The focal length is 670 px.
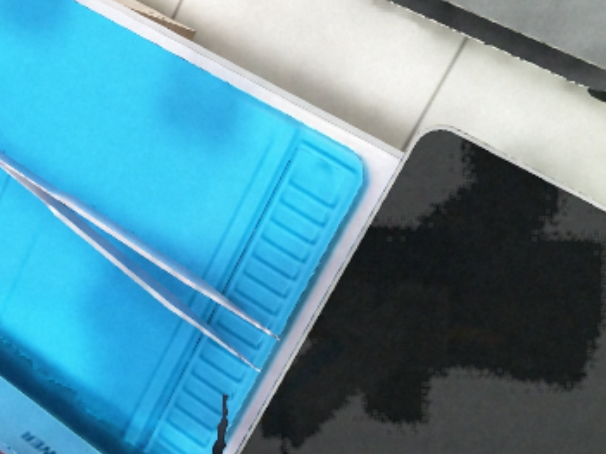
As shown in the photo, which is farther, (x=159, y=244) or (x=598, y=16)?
(x=598, y=16)

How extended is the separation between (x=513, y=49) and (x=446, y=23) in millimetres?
73

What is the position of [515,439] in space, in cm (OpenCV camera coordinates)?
(5.8, 5.8, 19.5)

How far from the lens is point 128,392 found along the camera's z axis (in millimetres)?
228

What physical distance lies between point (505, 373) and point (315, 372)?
0.053 m

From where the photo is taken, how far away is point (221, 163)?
0.694ft

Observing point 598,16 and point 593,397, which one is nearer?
point 593,397

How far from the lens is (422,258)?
7.67 inches

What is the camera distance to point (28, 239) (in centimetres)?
23.1

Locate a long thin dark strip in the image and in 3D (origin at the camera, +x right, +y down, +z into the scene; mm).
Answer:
(218, 451), at (-23, 59, 180)

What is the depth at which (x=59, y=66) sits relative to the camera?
0.726 feet

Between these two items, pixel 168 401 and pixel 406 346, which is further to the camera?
pixel 168 401

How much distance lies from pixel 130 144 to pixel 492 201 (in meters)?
0.114

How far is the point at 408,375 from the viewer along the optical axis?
0.200 m

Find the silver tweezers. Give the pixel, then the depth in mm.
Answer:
[80, 228], 218 mm

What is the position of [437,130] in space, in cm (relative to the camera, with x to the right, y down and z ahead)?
(3.7, -2.7, 19.0)

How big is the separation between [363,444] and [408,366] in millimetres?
28

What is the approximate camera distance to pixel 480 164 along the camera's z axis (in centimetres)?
18.8

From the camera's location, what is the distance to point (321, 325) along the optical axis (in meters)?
0.204
